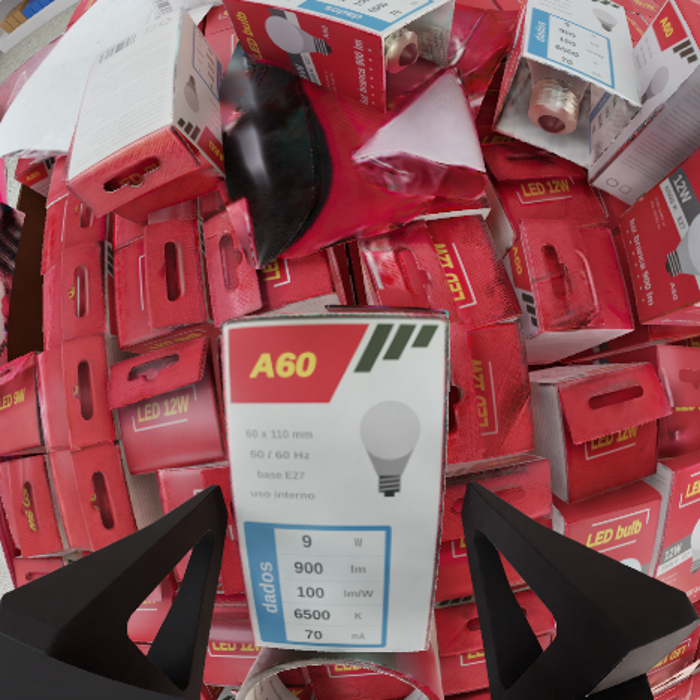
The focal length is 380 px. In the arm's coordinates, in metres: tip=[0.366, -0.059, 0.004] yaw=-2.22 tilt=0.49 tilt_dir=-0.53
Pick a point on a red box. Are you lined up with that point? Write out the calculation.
Red box: at (18, 424)
Spot straight below the gripper: (352, 473)
Offset right in the image: about -0.203 m
Offset up in the image: about 0.019 m
Image right, in the arm's axes = (cos(yaw), sin(yaw)) = (cos(-2.22), sin(-2.22)) = (-0.605, -0.797)
Image up, in the arm's axes = (-sin(yaw), cos(yaw)) = (0.797, -0.605)
Move = offset right * image right + offset up * image up = -0.203 * (-0.605, -0.797) + 0.019 * (0.797, -0.605) = (0.138, 0.150) m
Target = tip + move = (0.366, -0.059) + (0.138, 0.150) = (0.504, 0.091) m
Length of the move = sqrt(0.138^2 + 0.150^2) = 0.204 m
Lined up (within 0.02 m)? 0.204 >= 0.02, so no
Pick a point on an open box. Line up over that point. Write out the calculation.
Open box: at (549, 38)
Spot straight below the gripper: (352, 473)
Offset right in the image: about 0.094 m
Offset up in the image: about 0.189 m
Image right, in the arm's axes = (cos(yaw), sin(yaw)) = (cos(-2.22), sin(-2.22)) = (-0.605, -0.797)
Image up, in the arm's axes = (-sin(yaw), cos(yaw)) = (0.797, -0.605)
Move = offset right * image right + offset up * image up = 0.094 * (-0.605, -0.797) + 0.189 * (0.797, -0.605) = (0.094, -0.189) m
Target = tip + move = (0.366, -0.059) + (0.094, -0.189) = (0.460, -0.248) m
Length of the move = sqrt(0.094^2 + (-0.189)^2) = 0.211 m
Lined up before moving (within 0.02 m)? 0.211 >= 0.02, so no
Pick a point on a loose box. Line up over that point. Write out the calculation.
Loose box: at (346, 33)
Spot straight below the gripper: (352, 473)
Offset right in the image: about 0.004 m
Offset up in the image: about 0.187 m
Image right, in the arm's axes = (cos(yaw), sin(yaw)) = (cos(-2.22), sin(-2.22)) = (-0.605, -0.797)
Image up, in the arm's axes = (-sin(yaw), cos(yaw)) = (0.797, -0.605)
Move = offset right * image right + offset up * image up = 0.004 * (-0.605, -0.797) + 0.187 * (0.797, -0.605) = (0.147, -0.116) m
Target = tip + move = (0.366, -0.059) + (0.147, -0.116) = (0.513, -0.175) m
Length of the move = sqrt(0.147^2 + (-0.116)^2) = 0.187 m
Lined up before moving (within 0.02 m)? 0.187 >= 0.02, so no
